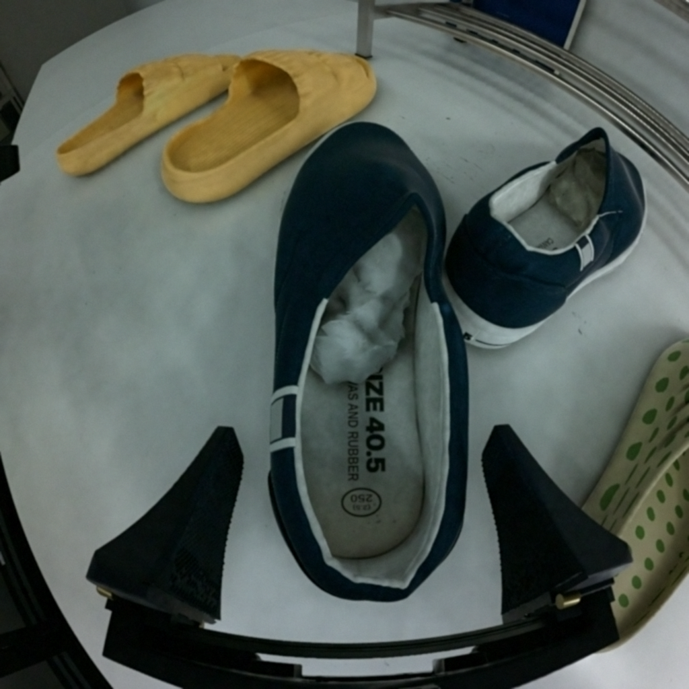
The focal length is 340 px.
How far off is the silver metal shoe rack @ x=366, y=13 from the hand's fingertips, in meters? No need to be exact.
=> 0.45 meters.
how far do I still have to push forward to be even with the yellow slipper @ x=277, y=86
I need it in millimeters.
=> 285 millimeters.
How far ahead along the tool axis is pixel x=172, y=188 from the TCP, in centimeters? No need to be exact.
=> 15 centimeters.
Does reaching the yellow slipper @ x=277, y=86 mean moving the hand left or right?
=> Left.
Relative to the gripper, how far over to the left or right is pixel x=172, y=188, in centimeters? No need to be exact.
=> Left by 13 centimeters.
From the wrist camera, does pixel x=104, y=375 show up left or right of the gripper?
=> Left.
